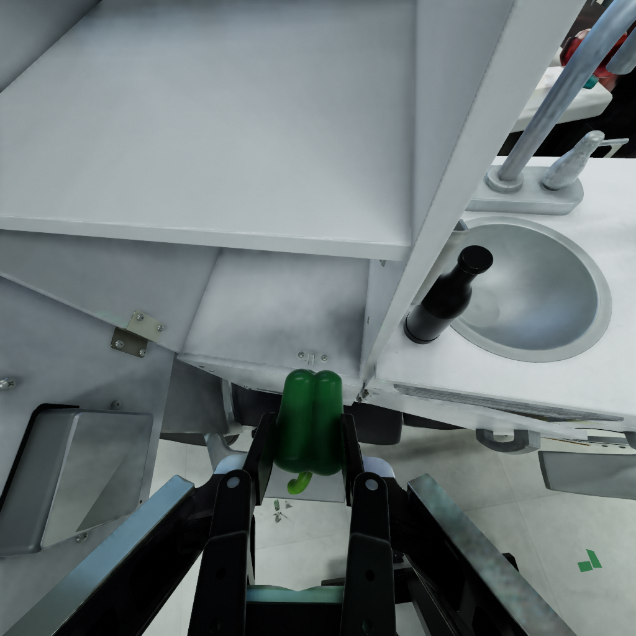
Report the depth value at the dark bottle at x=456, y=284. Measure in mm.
149 mm
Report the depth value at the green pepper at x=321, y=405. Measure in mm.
136 mm
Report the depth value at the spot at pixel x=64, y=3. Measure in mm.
171 mm
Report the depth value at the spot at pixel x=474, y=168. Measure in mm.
54 mm
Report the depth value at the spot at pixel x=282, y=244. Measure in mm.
93 mm
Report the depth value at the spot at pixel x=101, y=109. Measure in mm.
131 mm
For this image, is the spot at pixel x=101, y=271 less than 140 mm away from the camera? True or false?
False
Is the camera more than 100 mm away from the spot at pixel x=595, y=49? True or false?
True
